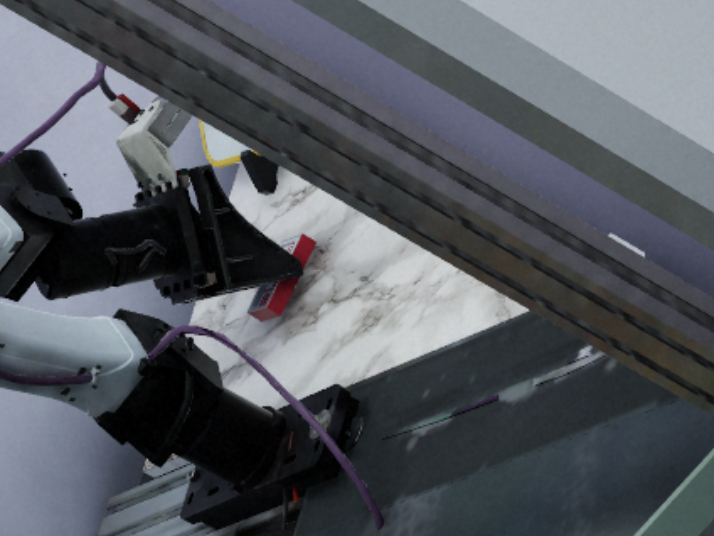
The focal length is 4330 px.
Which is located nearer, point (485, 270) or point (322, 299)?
point (485, 270)

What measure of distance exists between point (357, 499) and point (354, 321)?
7.72 inches

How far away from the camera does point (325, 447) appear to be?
3190 mm

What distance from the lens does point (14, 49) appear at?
141.91 inches

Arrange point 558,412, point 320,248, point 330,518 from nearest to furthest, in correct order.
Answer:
1. point 558,412
2. point 330,518
3. point 320,248

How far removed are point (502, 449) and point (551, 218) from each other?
75.3 centimetres

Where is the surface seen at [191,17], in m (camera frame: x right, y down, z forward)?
(-0.084, -0.126, 2.182)

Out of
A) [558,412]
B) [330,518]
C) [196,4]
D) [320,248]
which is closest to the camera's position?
[196,4]

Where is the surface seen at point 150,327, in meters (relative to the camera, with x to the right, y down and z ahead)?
(-0.155, 0.045, 3.241)

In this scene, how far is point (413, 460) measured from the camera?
3.110 meters

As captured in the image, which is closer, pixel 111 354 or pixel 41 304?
pixel 111 354

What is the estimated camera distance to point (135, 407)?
321.8 cm

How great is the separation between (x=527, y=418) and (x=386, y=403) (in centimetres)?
21.7

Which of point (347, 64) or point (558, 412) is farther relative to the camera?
point (558, 412)

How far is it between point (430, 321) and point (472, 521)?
24.5 cm

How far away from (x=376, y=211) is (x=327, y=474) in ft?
3.123

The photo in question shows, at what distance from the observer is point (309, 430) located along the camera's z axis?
322.2 centimetres

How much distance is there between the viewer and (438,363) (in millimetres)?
3151

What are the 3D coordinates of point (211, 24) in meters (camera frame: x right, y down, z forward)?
(-0.074, -0.123, 2.186)

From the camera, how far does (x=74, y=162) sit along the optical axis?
11.835ft

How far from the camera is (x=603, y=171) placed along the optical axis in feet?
6.971

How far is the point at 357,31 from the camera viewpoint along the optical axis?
2.068 metres

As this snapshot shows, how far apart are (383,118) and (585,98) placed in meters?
0.153
